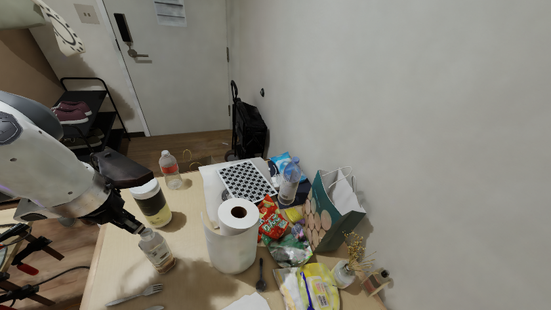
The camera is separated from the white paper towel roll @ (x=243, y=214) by 61 cm.
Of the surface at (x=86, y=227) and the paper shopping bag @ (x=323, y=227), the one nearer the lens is the paper shopping bag @ (x=323, y=227).
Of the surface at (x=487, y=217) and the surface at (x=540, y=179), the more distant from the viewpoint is the surface at (x=487, y=217).
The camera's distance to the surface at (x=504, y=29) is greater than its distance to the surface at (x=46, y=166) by 6 cm.
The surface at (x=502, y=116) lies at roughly 36 cm from the camera.
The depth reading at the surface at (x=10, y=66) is 137 cm.
